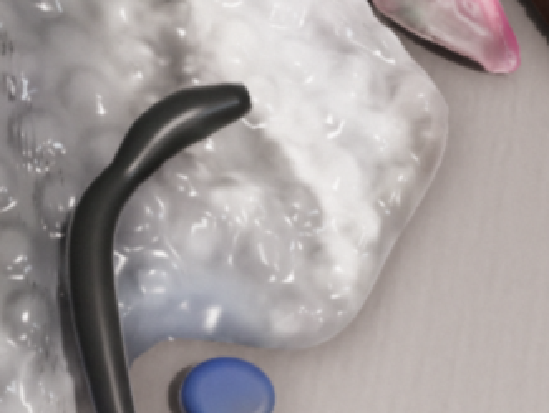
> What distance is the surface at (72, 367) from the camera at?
Roughly 5.4 in
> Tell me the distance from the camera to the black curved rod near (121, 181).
Roughly 5.5 in
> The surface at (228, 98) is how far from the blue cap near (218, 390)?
Roughly 1.7 in
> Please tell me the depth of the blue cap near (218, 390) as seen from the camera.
Roughly 5.5 in
